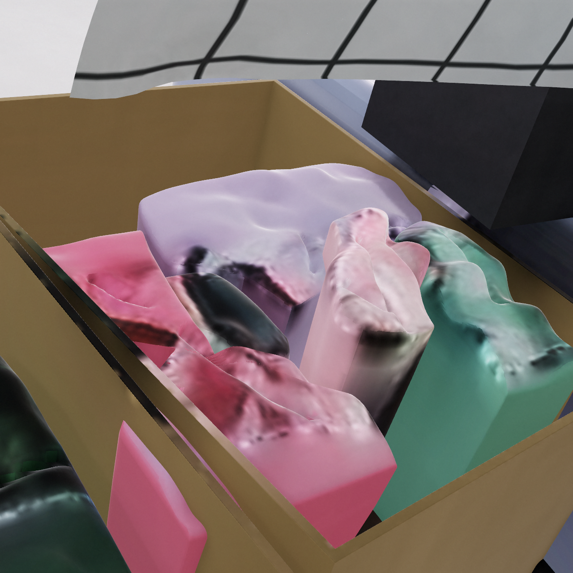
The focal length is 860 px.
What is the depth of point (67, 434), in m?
0.444
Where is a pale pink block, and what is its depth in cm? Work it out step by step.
Location: (378, 272)
Edges: (315, 309), (431, 333)
Apparent size = sqrt((431 - 315)**2 + (333 - 309)**2) = 118 px
Physical size ~ 6.8 cm
Depth = focal length * physical size / apparent size = 860 * 6.8 / 118 = 49.6 cm
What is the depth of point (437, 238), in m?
0.549
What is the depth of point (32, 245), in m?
0.452
